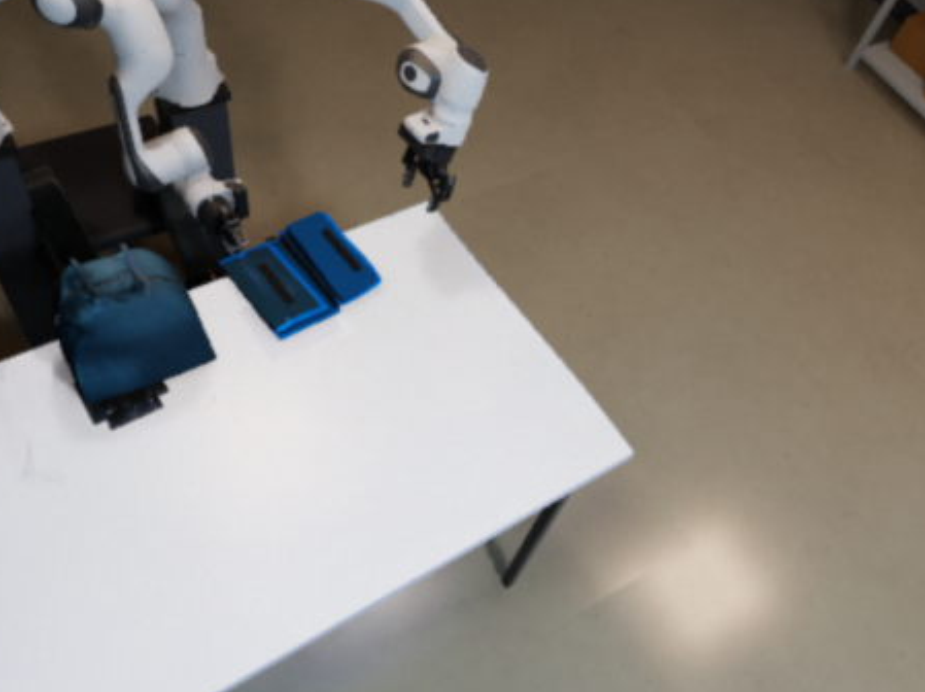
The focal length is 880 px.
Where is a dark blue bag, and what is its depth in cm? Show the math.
Location: (110, 338)
Opposite edges: (60, 343), (187, 292)
Size in pixels = sqrt((187 - 60)**2 + (343 - 292)**2) = 137 px
Actual size ~ 24.2 cm
Distance from the camera = focal length * actual size / size in pixels = 880 * 24.2 / 137 = 155.4 cm
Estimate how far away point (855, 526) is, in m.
2.741
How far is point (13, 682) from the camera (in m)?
1.444
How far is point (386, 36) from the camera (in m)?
3.553
